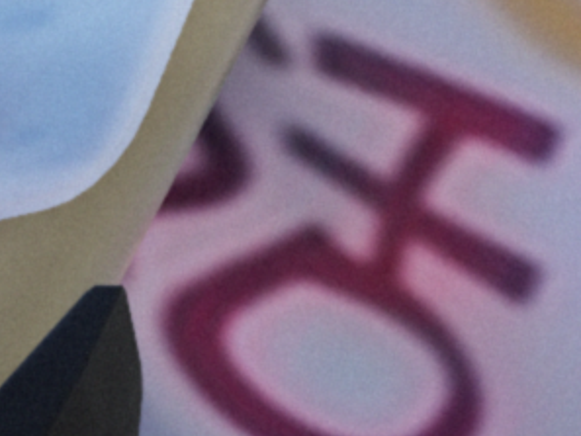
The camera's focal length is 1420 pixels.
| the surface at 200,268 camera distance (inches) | 9.0 |
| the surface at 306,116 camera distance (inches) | 8.4 |
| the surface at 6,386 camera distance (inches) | 4.6 |
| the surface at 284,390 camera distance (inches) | 8.5 |
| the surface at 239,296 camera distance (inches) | 8.7 |
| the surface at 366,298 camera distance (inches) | 8.2 |
